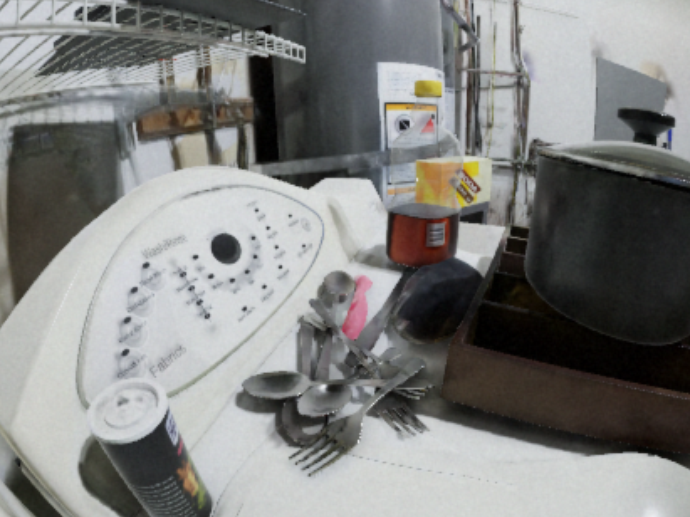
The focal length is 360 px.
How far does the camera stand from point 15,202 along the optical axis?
0.346 meters

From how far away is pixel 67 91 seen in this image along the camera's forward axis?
39.8 cm

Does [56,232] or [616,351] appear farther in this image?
[56,232]

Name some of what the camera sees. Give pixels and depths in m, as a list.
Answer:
- black can [143,412]: 0.133 m
- fork [345,437]: 0.212 m
- spoon [252,385]: 0.257 m

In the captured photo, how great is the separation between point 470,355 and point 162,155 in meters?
0.662

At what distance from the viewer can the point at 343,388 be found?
10.04 inches

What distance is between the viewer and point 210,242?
30.2 cm

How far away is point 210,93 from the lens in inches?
27.42

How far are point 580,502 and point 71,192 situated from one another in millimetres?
675

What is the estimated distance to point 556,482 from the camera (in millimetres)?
158

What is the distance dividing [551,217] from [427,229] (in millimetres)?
203

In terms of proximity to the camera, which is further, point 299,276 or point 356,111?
point 356,111

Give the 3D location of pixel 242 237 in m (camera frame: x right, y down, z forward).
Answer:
(-0.099, -0.021, 0.341)

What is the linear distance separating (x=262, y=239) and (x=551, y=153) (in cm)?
27.9

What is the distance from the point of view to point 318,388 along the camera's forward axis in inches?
9.96

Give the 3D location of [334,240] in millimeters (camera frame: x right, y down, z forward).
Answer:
(-14, -24, 496)

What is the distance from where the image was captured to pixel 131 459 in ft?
0.398

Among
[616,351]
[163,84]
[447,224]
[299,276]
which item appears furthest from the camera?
[163,84]
